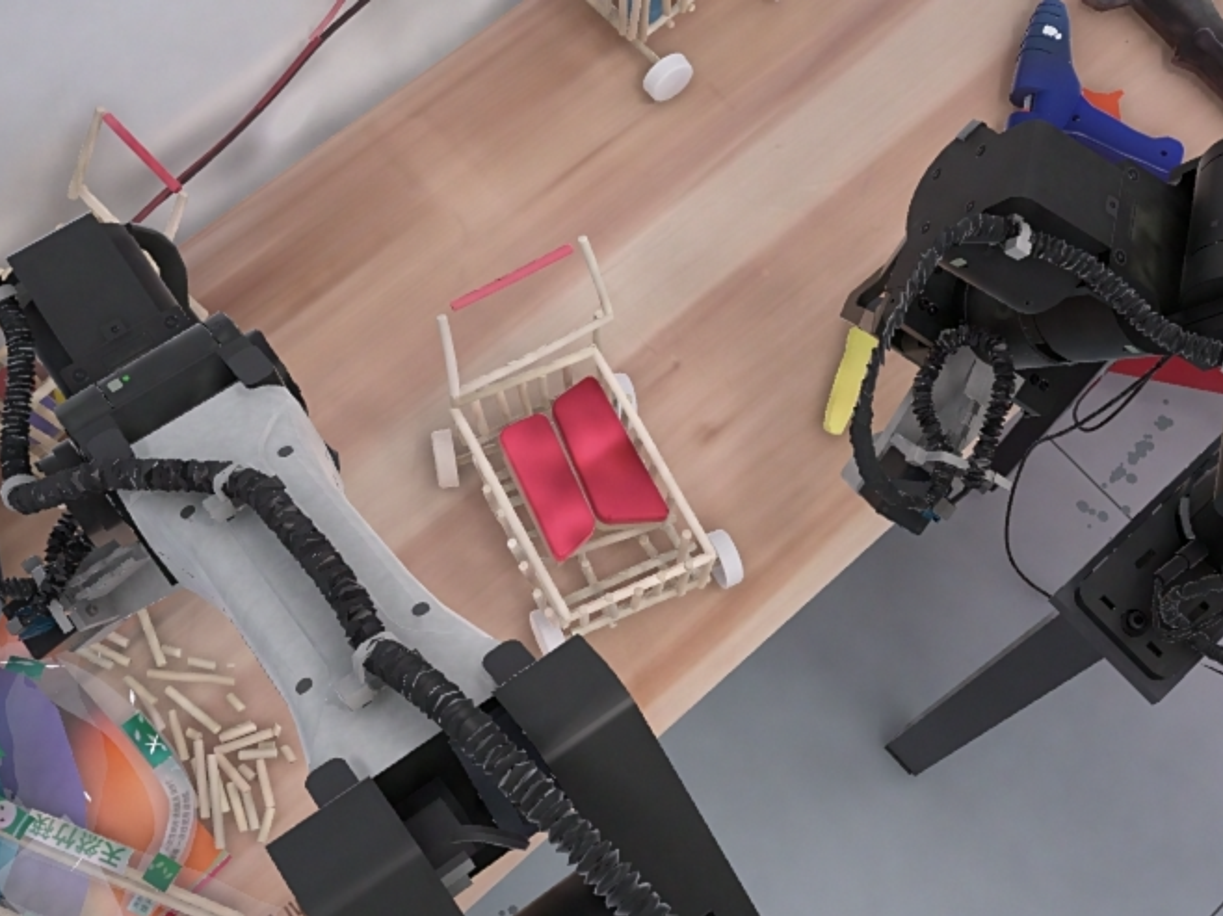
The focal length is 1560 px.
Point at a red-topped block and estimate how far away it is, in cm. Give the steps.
Position in the image: (604, 444)
Edges: (564, 392), (637, 527)
Size in the image = √((637 − 564)² + (527 − 392)²) = 153 px
Actual size ≈ 7.9 cm
Depth = focal length × actual size / size in the image = 1560 × 7.9 / 153 = 80.5 cm
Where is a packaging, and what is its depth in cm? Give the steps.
Position in the image: (41, 905)
Edges: (13, 803), (98, 806)
Size in the image = √((98 − 13)² + (806 − 803)²) = 85 px
Actual size ≈ 4.2 cm
Depth = focal length × actual size / size in the image = 1560 × 4.2 / 85 = 77.1 cm
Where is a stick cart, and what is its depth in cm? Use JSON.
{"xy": [720, 560], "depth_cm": 83.9}
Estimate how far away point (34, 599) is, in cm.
65.0
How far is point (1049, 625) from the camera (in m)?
1.098
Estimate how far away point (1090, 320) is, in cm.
65.7
